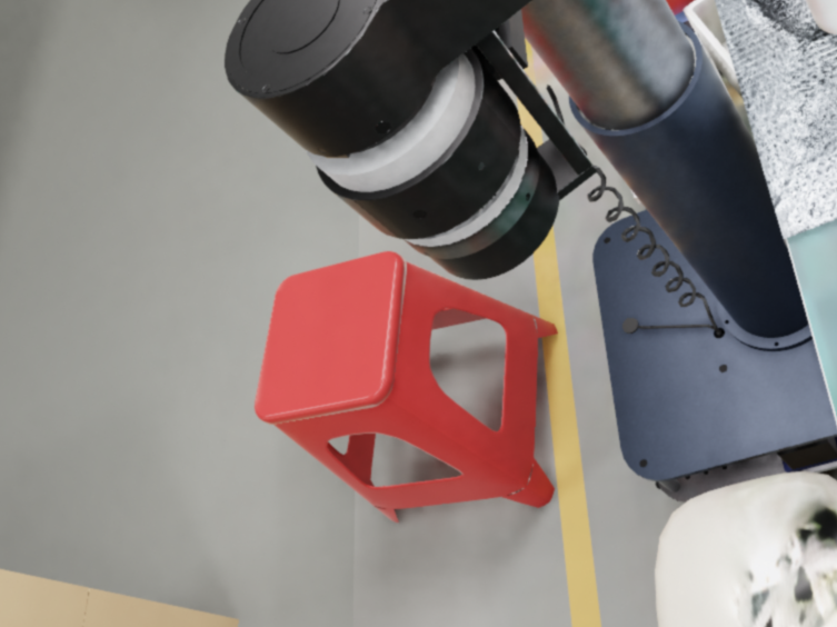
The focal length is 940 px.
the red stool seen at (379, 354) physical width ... 0.51 m
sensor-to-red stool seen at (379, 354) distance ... 1.51 m
